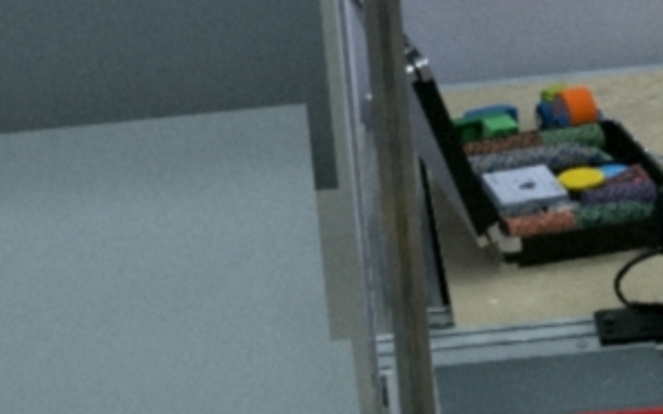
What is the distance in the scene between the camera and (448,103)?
3141 millimetres

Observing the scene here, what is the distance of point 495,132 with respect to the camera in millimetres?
2970

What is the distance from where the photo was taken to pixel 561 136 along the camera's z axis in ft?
9.466

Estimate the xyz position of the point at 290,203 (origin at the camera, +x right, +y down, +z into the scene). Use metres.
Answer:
(-0.045, -0.004, 2.883)

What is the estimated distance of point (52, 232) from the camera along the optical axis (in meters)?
2.868

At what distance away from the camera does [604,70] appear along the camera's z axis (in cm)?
322.1

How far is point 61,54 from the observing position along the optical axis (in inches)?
125.79

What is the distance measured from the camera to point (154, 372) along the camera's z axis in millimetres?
2497

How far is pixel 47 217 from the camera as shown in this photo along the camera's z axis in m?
2.913

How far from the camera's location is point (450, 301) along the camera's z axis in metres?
2.618

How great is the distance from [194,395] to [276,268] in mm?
304

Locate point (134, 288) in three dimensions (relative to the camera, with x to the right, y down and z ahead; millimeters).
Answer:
(-203, 84, 2701)

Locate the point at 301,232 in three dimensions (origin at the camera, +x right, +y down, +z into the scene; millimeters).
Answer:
(-32, 27, 2801)
